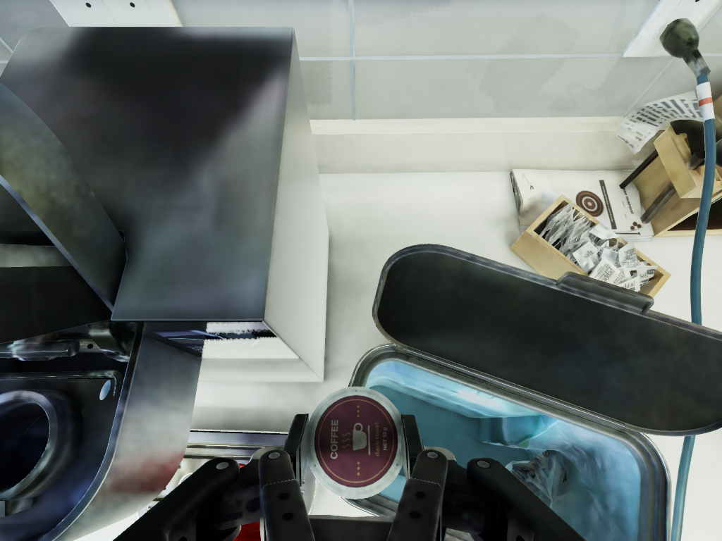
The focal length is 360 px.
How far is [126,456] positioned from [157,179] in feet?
0.529

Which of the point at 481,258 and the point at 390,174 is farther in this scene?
the point at 390,174

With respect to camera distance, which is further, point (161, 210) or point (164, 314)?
point (161, 210)

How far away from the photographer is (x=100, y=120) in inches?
9.31

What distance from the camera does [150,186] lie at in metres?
0.217

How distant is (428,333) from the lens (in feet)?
0.887

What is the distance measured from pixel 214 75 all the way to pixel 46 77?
117 mm

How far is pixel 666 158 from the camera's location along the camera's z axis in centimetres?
49.4

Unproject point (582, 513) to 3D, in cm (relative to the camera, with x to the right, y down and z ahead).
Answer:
(20.0, 22.0, 32.6)

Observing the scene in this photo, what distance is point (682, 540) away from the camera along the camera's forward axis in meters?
0.422

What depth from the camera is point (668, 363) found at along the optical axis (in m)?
0.217

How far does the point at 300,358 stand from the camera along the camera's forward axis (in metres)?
0.305

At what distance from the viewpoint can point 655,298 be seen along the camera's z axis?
1.760 feet

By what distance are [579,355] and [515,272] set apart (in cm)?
8.3

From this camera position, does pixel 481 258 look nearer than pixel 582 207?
Yes

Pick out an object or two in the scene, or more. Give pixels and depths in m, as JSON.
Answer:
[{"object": "cable", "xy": [711, 154], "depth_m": 0.374}]

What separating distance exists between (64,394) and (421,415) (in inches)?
14.86

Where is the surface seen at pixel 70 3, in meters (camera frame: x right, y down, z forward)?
(-0.303, -0.280, 0.376)
